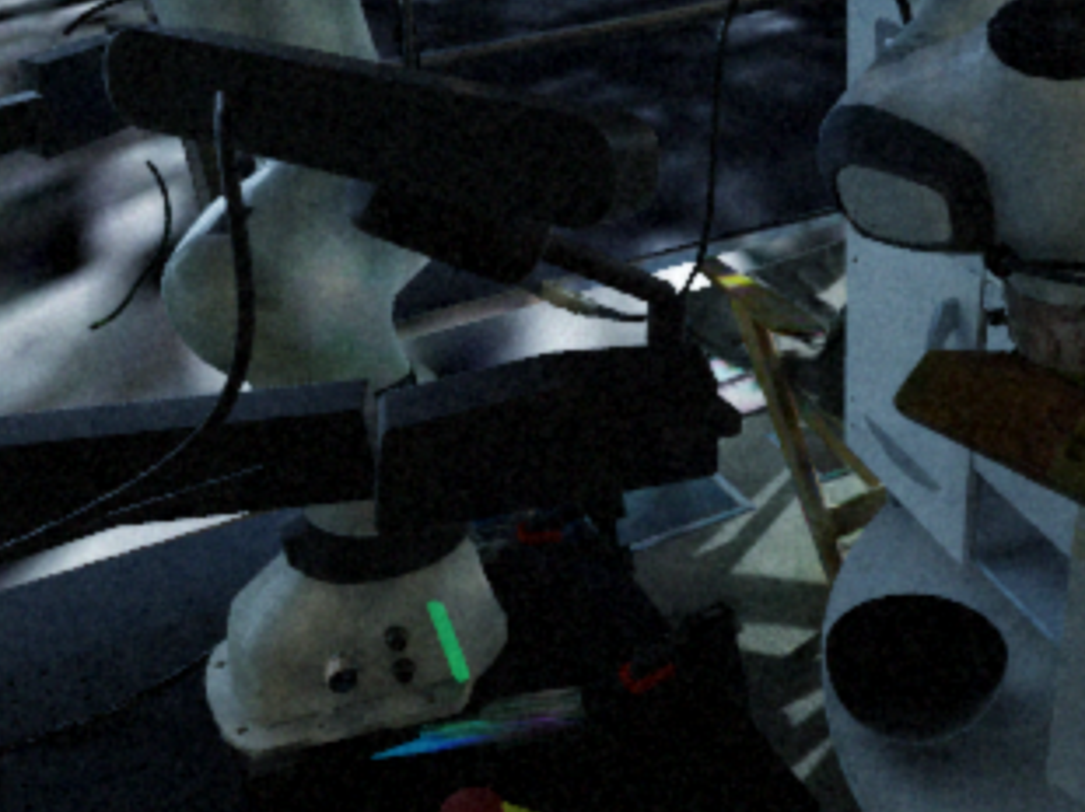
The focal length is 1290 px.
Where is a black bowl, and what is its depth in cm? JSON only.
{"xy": [890, 680], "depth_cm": 118.5}
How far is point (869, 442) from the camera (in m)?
1.359
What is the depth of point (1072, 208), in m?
0.597
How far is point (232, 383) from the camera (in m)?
0.353
